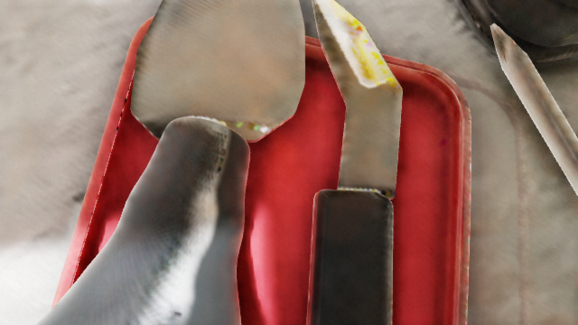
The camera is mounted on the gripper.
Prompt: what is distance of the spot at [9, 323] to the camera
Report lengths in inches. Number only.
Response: 3.6

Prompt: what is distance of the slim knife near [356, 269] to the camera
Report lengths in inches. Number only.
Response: 3.7

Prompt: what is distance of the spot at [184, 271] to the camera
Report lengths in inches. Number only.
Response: 2.9

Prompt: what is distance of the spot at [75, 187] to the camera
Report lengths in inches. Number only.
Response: 4.0

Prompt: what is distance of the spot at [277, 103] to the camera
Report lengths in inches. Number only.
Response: 3.8

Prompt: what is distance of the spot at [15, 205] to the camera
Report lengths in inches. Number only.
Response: 3.8

